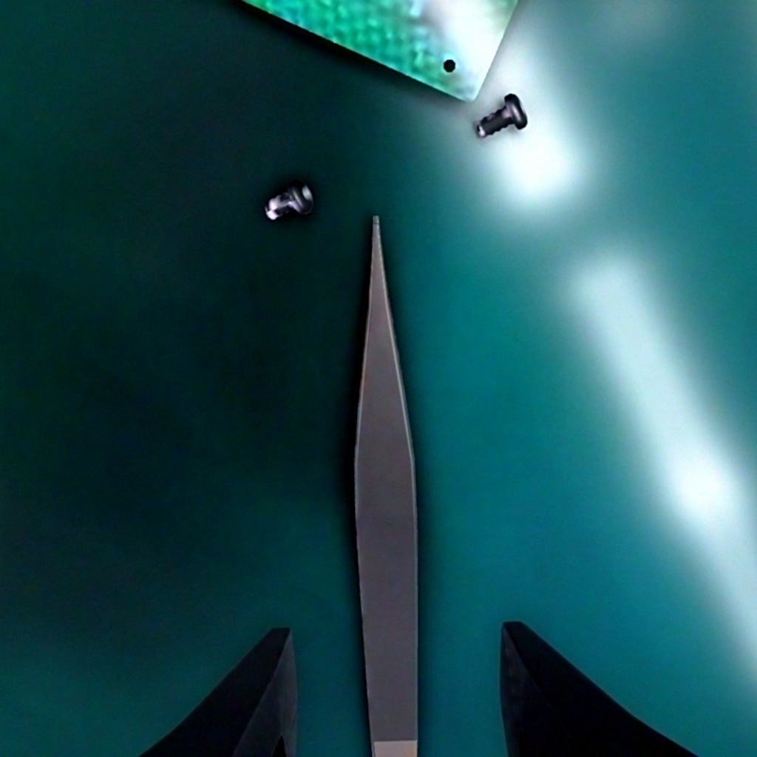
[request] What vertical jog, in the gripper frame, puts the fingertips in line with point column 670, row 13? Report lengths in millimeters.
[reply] 88 mm up
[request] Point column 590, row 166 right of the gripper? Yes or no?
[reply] yes
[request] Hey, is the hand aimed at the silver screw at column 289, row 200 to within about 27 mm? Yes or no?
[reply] no
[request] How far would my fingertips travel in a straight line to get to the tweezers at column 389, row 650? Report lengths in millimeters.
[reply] 28 mm
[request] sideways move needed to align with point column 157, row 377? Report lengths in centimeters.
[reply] 3.9 cm to the left
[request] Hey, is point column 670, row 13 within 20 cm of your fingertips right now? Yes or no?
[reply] yes
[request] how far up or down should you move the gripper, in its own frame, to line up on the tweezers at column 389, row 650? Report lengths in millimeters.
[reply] 17 mm down
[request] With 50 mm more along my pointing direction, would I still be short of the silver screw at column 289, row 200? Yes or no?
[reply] no
